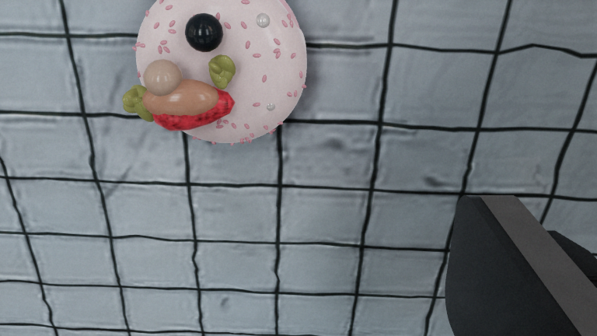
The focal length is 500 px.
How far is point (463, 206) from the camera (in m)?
0.071
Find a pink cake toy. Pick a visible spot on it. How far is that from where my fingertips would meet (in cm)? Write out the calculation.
Where the fingertips would meet: at (181, 228), depth ≈ 8.2 cm
Pink cake toy: at (212, 81), depth ≈ 18.2 cm
Forward = object depth − fingertip depth = 18.2 − 8.2 = 10.0 cm
Right of the fingertips ≈ -1.2 cm
Down from the fingertips ≈ -4.2 cm
Distance = √(forward² + right² + down²) = √(10.0² + (-1.2)² + (-4.2)²) = 10.9 cm
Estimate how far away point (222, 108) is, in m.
0.185
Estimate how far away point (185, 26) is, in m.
0.178
